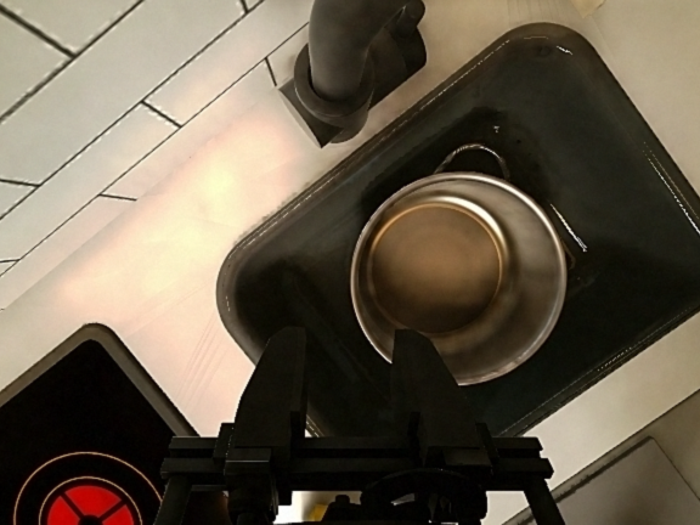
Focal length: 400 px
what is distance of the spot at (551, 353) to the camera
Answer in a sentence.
Seen from the camera, the spot at (551, 353) lies at a depth of 25.5 centimeters.

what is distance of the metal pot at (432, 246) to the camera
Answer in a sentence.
Seen from the camera, the metal pot at (432, 246) lies at a depth of 28.0 centimeters.

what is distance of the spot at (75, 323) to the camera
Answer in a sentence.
Seen from the camera, the spot at (75, 323) lies at a depth of 21.8 centimeters.

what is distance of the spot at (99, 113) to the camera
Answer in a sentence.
Seen from the camera, the spot at (99, 113) lies at a depth of 13.0 centimeters.

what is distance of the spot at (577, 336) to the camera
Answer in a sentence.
Seen from the camera, the spot at (577, 336) lies at a depth of 25.3 centimeters.

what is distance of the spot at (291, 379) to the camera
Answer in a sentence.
Seen from the camera, the spot at (291, 379) lies at a depth of 11.4 centimeters.

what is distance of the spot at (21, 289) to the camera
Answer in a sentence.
Measured from the camera, the spot at (21, 289) is 21.0 centimeters away.

